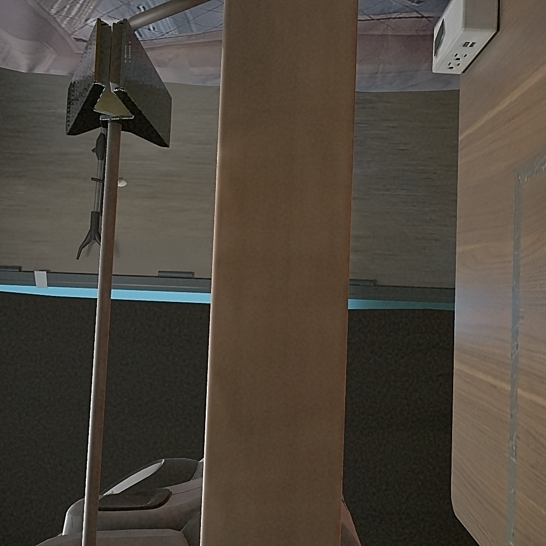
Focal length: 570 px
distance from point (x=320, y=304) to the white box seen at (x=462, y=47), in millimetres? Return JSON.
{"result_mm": 762}

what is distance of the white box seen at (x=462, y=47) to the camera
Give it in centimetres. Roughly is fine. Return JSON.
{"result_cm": 76}

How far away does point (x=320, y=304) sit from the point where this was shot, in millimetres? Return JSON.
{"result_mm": 112}

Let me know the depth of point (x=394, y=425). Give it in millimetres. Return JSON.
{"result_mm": 1966}

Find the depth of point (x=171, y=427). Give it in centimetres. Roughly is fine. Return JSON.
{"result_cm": 196}

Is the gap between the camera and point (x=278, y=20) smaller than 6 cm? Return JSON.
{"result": false}

